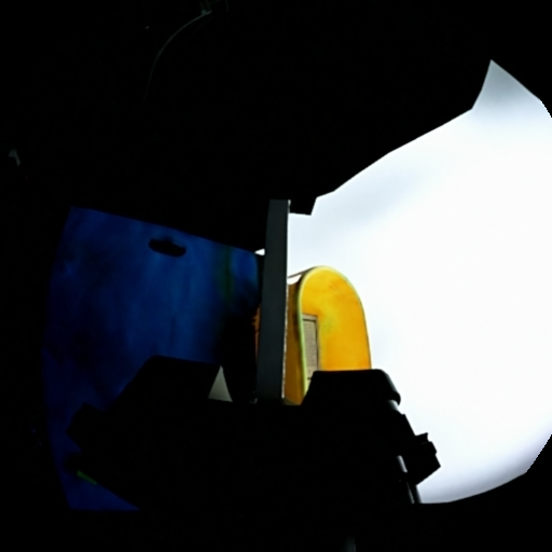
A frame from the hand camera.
What distance is the spot at pixel (300, 360) from the camera at (metres)? Just the number. 0.274
Out of the spot at pixel (230, 307) and the box near (274, 314), which one is the farther away? spot at pixel (230, 307)
Tell me how far into the scene the spot at pixel (292, 383) sits, measured from the camera. (Unit: metres) Just the number. 0.284
